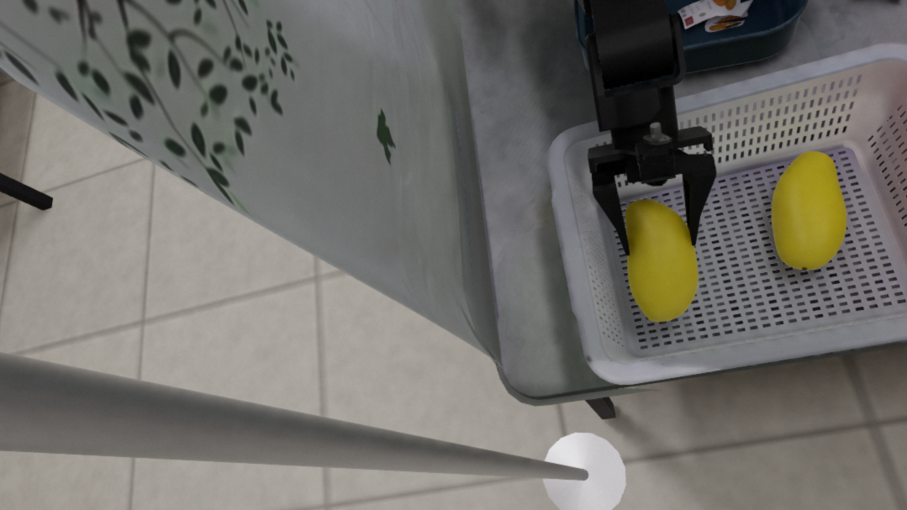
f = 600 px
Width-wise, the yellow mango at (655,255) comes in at 0.062 metres.
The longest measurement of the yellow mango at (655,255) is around 0.112 metres.
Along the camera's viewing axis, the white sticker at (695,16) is 0.713 metres out.
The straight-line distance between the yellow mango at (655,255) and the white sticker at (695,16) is 0.354 metres.
